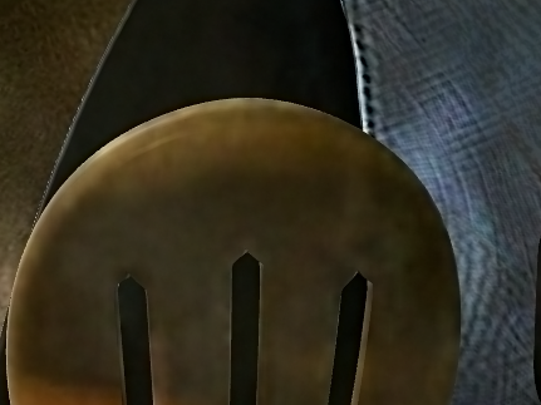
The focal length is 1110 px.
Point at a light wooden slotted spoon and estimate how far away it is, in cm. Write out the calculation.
Position in the image: (278, 201)
Endpoints: (21, 255), (460, 314)
Apparent span = sqrt((460 - 21)^2 + (314 - 255)^2) = 443 px
Physical span ≈ 5.5 cm
Distance = focal length * physical span / apparent span = 1110 * 5.5 / 443 = 13.8 cm
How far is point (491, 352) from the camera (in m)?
0.328
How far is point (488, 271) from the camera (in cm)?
34.1
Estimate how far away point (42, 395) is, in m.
0.143
